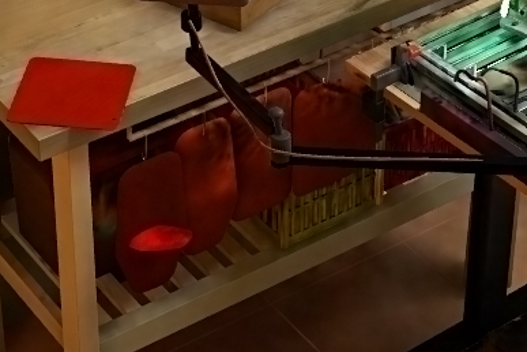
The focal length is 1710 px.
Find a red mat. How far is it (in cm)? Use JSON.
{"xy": [94, 92], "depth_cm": 284.4}
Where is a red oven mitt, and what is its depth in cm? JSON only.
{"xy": [147, 257], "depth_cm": 301.8}
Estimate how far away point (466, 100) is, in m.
2.818
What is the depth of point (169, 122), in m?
2.935
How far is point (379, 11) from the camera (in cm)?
304.4
